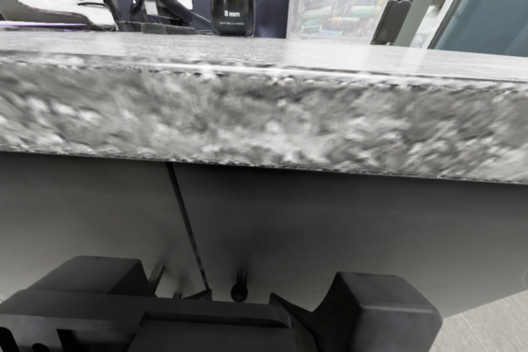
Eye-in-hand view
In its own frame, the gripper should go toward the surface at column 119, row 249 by 10.6cm to the left and 2.8cm up.
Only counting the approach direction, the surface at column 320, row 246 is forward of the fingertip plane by 0.6cm.
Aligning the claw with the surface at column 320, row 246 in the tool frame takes 6.1cm to the right and 4.3cm up.
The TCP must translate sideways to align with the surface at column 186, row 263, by 5.2cm to the left.
